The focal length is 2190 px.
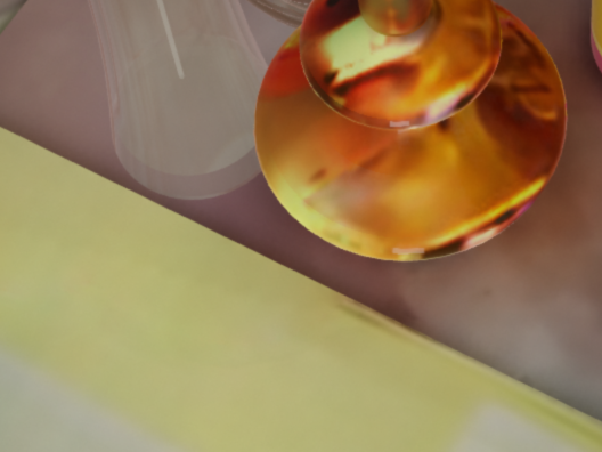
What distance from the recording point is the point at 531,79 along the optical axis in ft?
1.844

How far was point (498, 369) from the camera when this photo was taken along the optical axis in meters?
0.584

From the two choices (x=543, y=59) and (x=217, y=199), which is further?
(x=217, y=199)

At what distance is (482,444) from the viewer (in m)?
0.570

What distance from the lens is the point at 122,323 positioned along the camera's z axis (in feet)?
1.953

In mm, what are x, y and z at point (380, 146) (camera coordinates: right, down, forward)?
(20, -20, 546)

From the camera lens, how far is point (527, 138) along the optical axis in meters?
0.555

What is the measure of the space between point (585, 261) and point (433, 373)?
0.175ft

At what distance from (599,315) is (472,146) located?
0.227 ft

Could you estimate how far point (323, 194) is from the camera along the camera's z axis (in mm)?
554

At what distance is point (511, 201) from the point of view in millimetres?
551

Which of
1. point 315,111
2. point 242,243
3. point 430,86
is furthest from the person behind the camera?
point 242,243

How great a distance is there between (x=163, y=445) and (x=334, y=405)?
0.046 metres

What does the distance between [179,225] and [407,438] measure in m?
0.090

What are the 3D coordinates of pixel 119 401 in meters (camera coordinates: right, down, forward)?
(-0.049, 0.047, 0.585)

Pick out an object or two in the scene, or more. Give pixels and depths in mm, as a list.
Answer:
- orange glass perfume bottle (403,148): 545 mm

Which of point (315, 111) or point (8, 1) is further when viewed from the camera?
point (8, 1)

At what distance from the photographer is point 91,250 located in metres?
0.606
